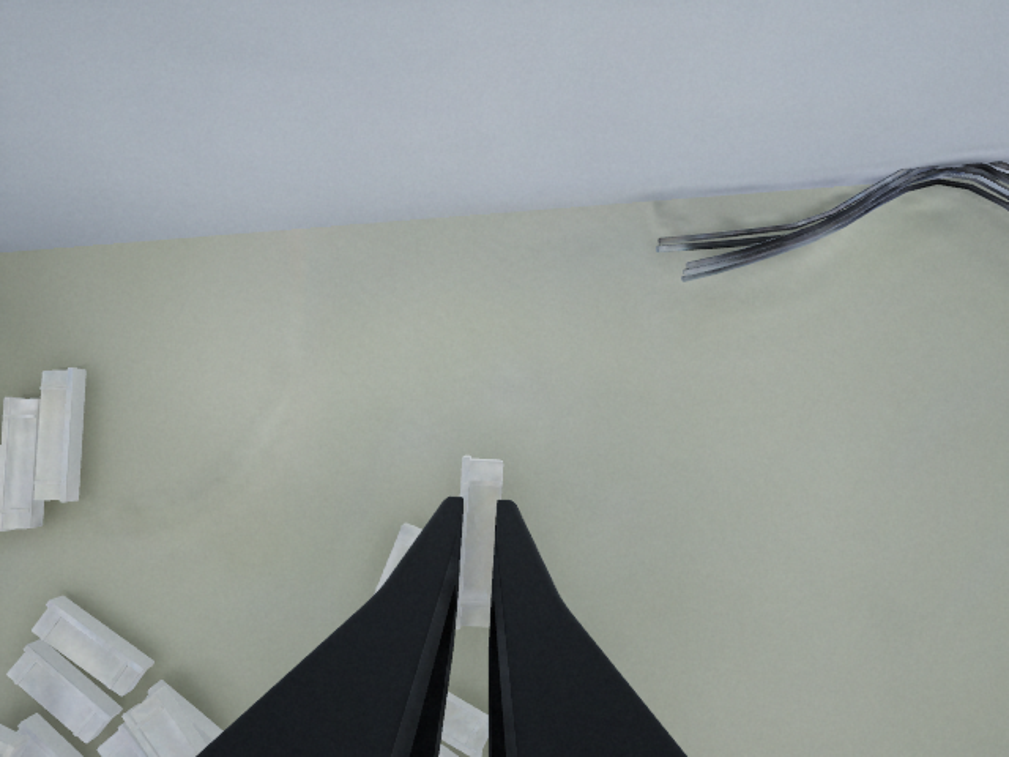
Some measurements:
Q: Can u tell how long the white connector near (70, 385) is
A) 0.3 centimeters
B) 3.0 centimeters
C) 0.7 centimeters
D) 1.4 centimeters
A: B
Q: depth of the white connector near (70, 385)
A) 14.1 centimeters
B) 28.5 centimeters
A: A
